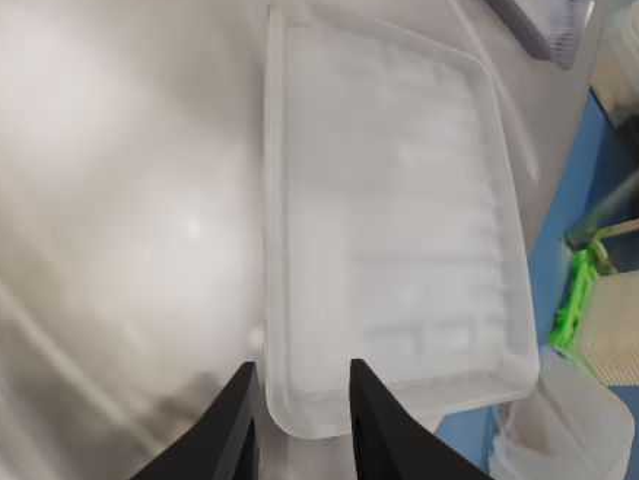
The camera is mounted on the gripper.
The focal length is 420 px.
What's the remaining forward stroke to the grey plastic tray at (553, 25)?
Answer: Around 28.5 centimeters
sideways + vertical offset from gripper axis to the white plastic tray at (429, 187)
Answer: Right: 6.0 centimeters and up: 1.7 centimeters
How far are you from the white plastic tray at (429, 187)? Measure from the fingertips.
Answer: Around 11.6 centimeters
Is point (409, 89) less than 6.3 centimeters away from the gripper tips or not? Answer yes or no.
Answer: No
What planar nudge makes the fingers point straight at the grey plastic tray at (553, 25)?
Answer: Right: 24.1 centimeters and up: 11.9 centimeters
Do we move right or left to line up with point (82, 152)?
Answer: Left
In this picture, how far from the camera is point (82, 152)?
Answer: Around 12.7 centimeters
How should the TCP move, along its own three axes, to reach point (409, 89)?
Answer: Right: 5.6 centimeters, up: 5.9 centimeters and forward: 13.0 centimeters
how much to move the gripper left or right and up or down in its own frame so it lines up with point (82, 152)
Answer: Left: 7.6 centimeters and up: 5.1 centimeters
